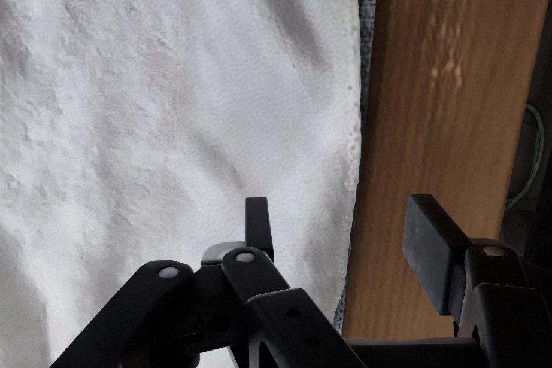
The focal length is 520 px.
| pixel <234, 170> position wrt fingertips | Left: 1.4 inches; up: 0.1 inches; forward: 1.6 inches. |
| estimated depth of pixel <438, 128> | 8.1 inches. |
| horizontal and vertical fingertip correction for pixel <438, 128> | Right: 1.8 inches; up: 0.8 inches. |
